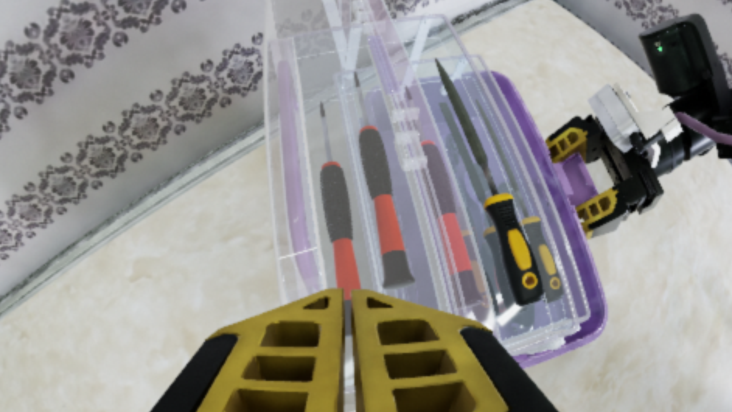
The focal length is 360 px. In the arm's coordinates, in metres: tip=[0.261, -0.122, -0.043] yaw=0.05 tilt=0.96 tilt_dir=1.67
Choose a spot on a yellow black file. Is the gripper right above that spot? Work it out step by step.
Yellow black file: pixel (515, 246)
Where the gripper would land: (350, 306)
Gap right in the picture ≈ 0.080 m
Gap up in the picture ≈ 0.033 m
Picture right, in the arm's axes = (cos(yaw), sin(yaw)) = (cos(0.05), sin(0.05)) = (0.999, 0.050)
Picture up, in the arm's axes = (-sin(yaw), cos(yaw)) = (-0.050, 0.999)
Move = gap right × picture right + gap up × picture up = 0.080 × (0.999, 0.050) + 0.033 × (-0.050, 0.999) = (0.078, 0.037) m
New position = tip + move = (0.261, -0.122) + (0.078, 0.037) = (0.339, -0.085) m
Distance to move = √(0.078² + 0.037²) = 0.086 m
Lined up (within 0.02 m)? 0.086 ≥ 0.02, so no
